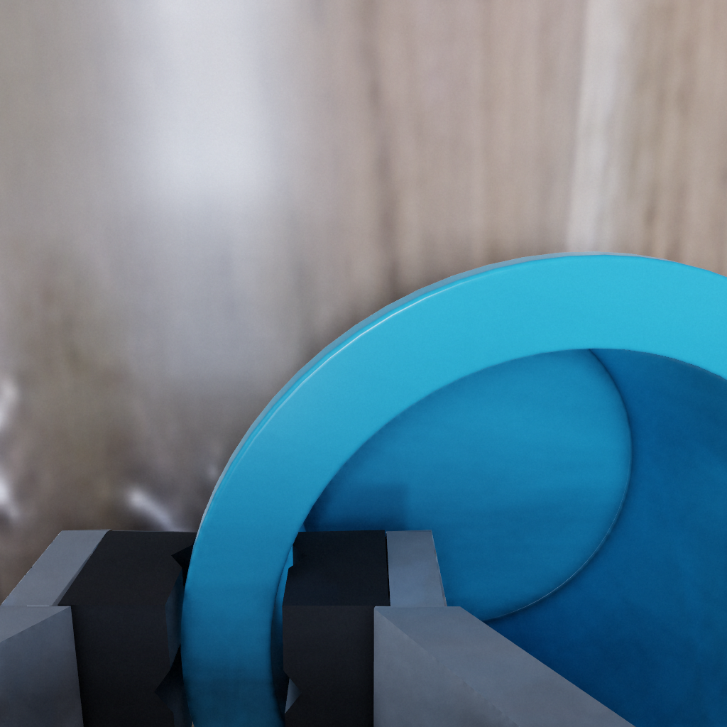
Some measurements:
- the surface at column 652, row 566 camera distance: 11.1 centimetres.
- the surface at column 706, row 116 range from camera: 11.0 centimetres.
- straight-line distance the surface at column 329, row 290 to the surface at column 269, row 515: 4.6 centimetres.
- camera depth of the surface at column 329, row 290: 11.0 centimetres.
- lens-to-surface at column 374, row 187 distance: 10.7 centimetres.
